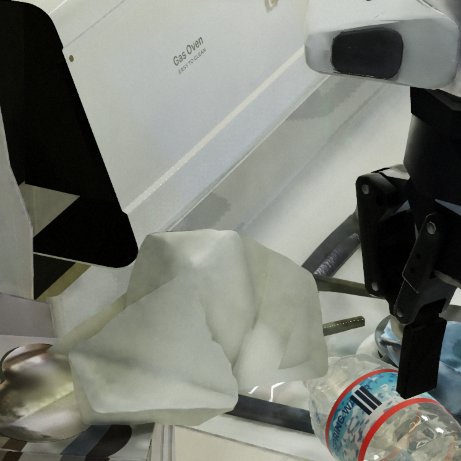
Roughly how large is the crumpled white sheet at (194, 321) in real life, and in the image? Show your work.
Physical size ≈ 12.9 cm
Endpoints: (71, 370), (312, 275)
Apparent size = √((312 - 71)² + (370 - 275)²) = 259 px
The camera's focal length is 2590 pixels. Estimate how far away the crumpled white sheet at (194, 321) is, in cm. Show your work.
Distance from the camera = focal length · physical size / apparent size = 2590 · 12.9 / 259 = 129.0 cm
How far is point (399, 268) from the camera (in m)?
1.220
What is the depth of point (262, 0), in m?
1.653
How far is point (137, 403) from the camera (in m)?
1.278
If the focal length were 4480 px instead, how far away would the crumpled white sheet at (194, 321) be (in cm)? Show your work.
Distance from the camera = focal length · physical size / apparent size = 4480 · 12.9 / 259 = 223.1 cm
